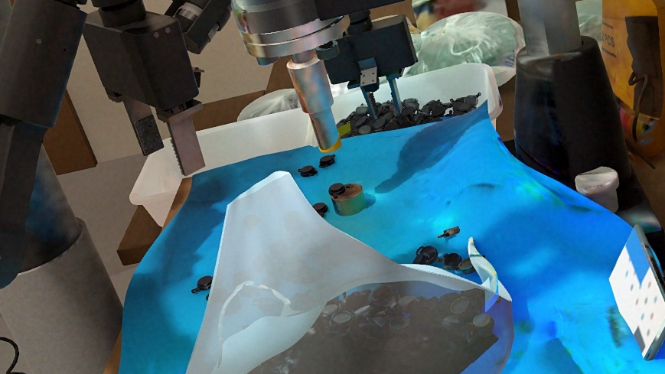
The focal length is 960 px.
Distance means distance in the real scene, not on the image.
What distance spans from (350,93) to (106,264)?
171.7cm

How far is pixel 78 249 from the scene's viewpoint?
4.946ft

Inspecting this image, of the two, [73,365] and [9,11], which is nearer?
[9,11]

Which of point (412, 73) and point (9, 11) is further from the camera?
point (412, 73)

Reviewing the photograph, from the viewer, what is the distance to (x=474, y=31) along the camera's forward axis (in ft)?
6.145

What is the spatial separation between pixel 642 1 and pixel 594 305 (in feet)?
1.813

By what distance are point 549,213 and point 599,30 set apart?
0.722 meters

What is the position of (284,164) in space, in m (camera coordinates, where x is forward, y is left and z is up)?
(1.566, 0.079, 0.038)

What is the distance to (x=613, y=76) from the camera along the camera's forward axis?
4.901ft

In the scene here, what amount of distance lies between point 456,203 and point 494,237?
0.091 m

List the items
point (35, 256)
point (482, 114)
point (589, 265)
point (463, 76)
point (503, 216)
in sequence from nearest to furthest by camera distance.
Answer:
1. point (589, 265)
2. point (503, 216)
3. point (482, 114)
4. point (35, 256)
5. point (463, 76)

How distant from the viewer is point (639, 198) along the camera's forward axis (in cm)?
123.9

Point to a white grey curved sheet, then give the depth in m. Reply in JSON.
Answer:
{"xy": [326, 325], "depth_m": 0.880}

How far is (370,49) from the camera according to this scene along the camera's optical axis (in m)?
1.516

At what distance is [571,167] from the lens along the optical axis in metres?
1.236

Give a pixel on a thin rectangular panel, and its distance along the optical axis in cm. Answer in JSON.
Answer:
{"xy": [643, 320], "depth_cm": 91.2}

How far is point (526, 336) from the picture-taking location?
1008 mm

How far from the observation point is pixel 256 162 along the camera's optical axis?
160.1 centimetres

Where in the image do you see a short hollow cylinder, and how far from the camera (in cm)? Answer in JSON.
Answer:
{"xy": [354, 203], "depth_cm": 134.7}

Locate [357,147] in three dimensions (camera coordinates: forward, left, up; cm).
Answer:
(154.7, -4.1, 6.3)
